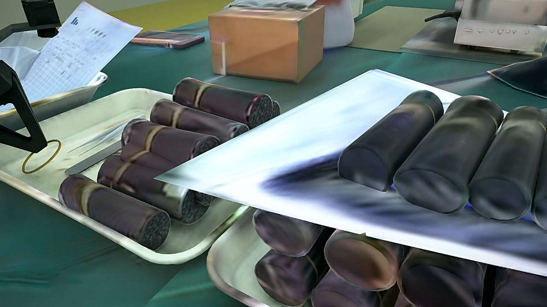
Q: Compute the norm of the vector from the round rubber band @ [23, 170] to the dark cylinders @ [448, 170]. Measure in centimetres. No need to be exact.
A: Approximately 38 centimetres.
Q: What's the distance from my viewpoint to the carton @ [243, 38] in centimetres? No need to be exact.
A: Approximately 62 centimetres.
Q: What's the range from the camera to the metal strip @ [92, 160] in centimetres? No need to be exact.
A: Approximately 41 centimetres.
